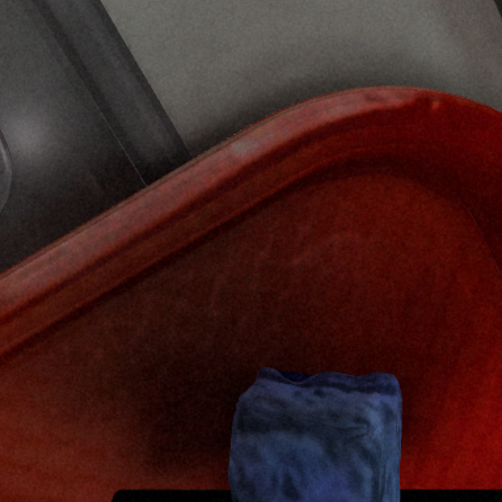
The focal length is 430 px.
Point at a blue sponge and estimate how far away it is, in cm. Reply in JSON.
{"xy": [336, 477], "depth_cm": 6.7}
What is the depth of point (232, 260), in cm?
10.5
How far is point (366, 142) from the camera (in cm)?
8.7
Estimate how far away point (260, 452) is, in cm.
7.3
